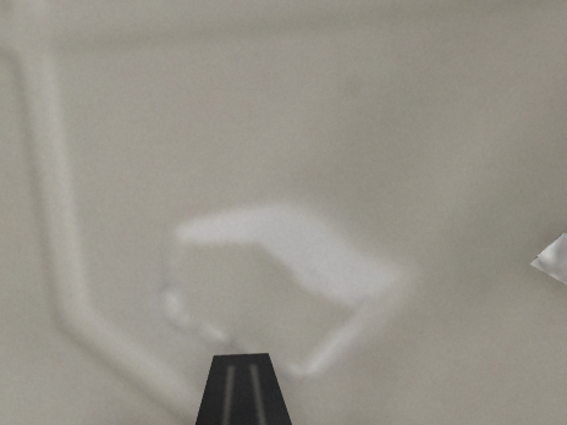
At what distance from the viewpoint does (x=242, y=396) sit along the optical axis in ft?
0.47

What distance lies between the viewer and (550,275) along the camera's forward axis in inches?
6.65

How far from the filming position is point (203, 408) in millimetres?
145

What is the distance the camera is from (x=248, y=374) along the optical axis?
14.3 centimetres

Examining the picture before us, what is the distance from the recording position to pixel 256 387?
144mm

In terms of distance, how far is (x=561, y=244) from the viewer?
167 millimetres

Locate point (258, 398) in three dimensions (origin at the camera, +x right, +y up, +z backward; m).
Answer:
(-0.004, -0.026, -0.144)

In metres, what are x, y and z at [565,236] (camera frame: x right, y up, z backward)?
(0.046, -0.004, -0.167)

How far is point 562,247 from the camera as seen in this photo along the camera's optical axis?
0.17m

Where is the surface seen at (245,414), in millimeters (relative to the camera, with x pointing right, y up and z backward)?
(-5, -29, -145)

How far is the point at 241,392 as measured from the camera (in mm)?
144

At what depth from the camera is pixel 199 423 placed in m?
0.14
